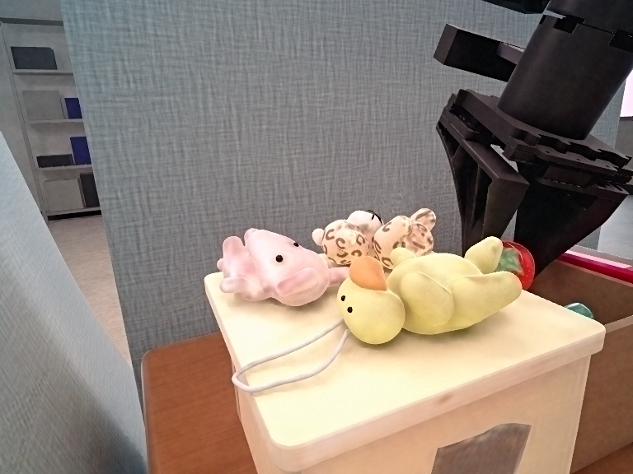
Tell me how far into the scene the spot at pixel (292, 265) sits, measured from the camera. 7.2 in
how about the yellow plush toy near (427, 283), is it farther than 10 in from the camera No
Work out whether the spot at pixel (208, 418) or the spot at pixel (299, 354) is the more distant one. The spot at pixel (208, 418)
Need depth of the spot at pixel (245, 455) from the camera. 9.1 in
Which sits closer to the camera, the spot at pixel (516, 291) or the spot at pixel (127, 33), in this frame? The spot at pixel (516, 291)
